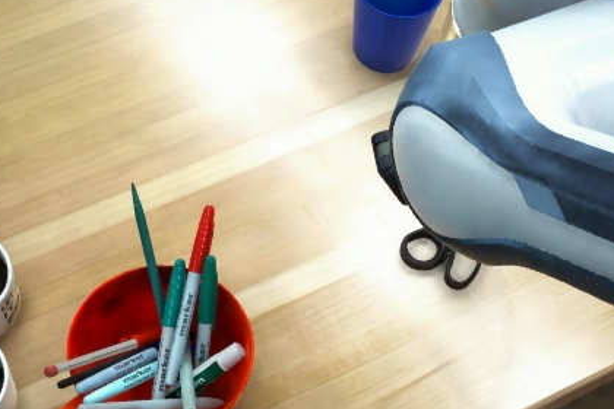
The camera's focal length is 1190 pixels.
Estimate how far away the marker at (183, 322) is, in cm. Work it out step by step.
True span ≈ 8.8 cm
Edges: (170, 385), (195, 273)
Apparent span = sqrt((195 - 170)^2 + (385 - 273)^2) = 115 px
Distance = focal length * true span / apparent span = 1190 * 8.8 / 115 = 91.1 cm
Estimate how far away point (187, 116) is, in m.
1.08
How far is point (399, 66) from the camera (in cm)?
111.7
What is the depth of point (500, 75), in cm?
49.5
